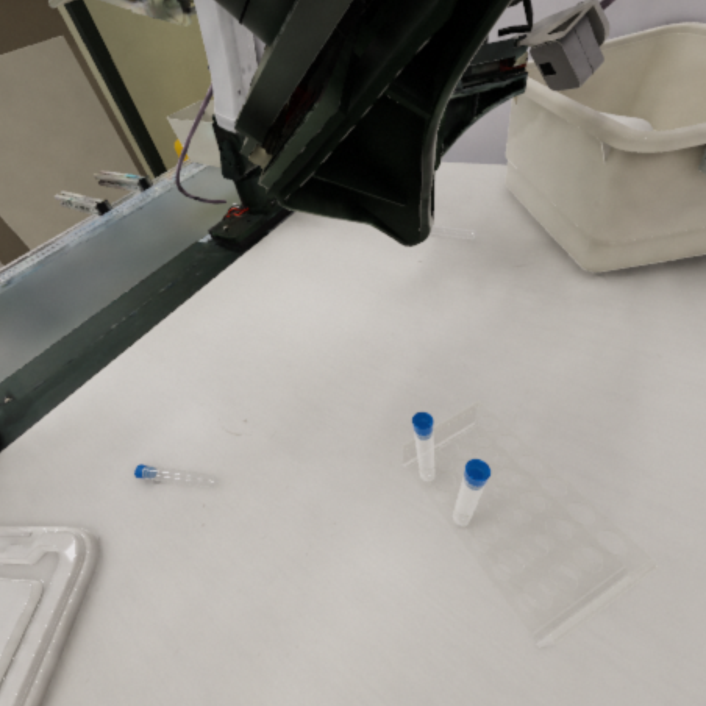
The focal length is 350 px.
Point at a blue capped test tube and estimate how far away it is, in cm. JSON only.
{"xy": [186, 475], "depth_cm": 31.8}
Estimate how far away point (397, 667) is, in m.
0.21
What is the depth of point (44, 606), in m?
0.26
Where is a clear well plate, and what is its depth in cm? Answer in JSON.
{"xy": [563, 617], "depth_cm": 18.6}
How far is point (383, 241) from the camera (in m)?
0.52
